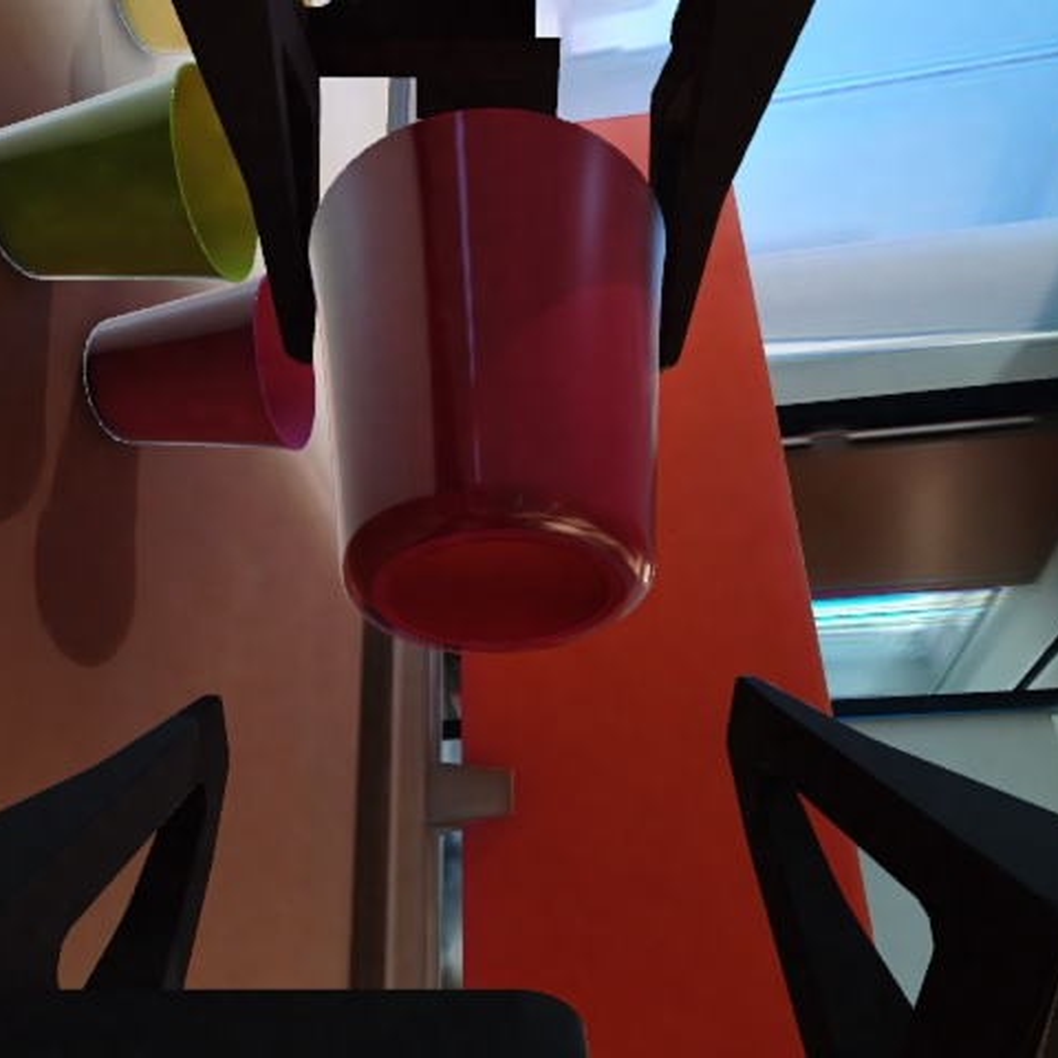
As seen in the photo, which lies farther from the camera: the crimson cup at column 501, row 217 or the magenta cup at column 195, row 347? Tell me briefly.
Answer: the magenta cup
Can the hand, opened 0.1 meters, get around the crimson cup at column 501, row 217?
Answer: yes
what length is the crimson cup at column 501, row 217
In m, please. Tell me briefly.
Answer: About 0.100 meters.
